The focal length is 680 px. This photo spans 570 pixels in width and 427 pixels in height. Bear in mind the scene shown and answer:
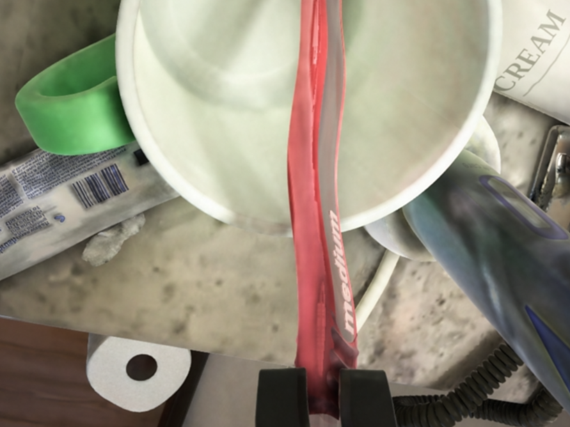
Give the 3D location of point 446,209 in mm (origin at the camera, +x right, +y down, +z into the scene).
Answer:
(46, -1, 192)

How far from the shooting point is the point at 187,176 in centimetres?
13.8

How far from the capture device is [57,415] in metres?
1.296

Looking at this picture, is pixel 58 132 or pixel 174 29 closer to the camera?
pixel 58 132

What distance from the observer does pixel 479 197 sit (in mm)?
185

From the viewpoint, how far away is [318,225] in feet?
0.386

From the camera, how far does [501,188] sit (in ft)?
0.617

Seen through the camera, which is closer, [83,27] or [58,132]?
[58,132]

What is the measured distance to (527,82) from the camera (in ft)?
0.716

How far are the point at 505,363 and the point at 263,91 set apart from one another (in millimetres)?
150

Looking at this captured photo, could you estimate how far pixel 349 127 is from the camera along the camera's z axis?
18.0cm

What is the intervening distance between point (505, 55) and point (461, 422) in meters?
0.375

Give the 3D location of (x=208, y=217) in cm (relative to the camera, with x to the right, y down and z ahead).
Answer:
(-2.6, 0.1, 23.5)

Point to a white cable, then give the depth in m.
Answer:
(379, 288), 0.256 m

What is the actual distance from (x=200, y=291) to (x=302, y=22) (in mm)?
128

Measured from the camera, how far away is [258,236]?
0.242m

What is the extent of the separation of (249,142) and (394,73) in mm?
42

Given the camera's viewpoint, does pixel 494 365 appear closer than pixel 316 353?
No
